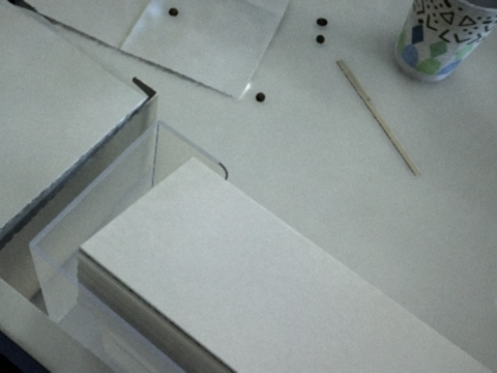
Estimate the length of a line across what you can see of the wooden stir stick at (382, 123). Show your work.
Real span ~ 13.5 cm
Edge pixels: (339, 60), (418, 175)
Span in the image = sqrt((418 - 339)**2 + (175 - 60)**2) = 140 px
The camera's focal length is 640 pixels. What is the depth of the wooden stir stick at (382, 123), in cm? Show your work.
Distance = focal length * real span / span in the image = 640 * 13.5 / 140 = 61.7 cm
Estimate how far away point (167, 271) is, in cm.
30.7
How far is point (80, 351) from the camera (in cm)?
36.8
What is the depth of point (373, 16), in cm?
65.3
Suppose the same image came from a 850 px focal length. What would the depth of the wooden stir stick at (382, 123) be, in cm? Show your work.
Distance = focal length * real span / span in the image = 850 * 13.5 / 140 = 82.0 cm
